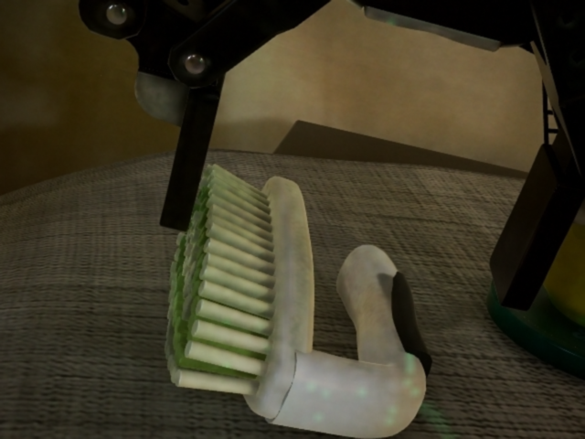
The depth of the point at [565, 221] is 9.3 inches.
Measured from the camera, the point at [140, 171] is 16.7 inches away.
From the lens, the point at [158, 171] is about 16.6 inches away.
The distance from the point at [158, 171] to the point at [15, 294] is 5.4 inches.
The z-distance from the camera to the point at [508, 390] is 11.3 inches.
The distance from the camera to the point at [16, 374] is 9.8 inches.
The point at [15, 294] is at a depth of 11.5 inches.
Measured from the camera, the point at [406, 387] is 9.3 inches away.
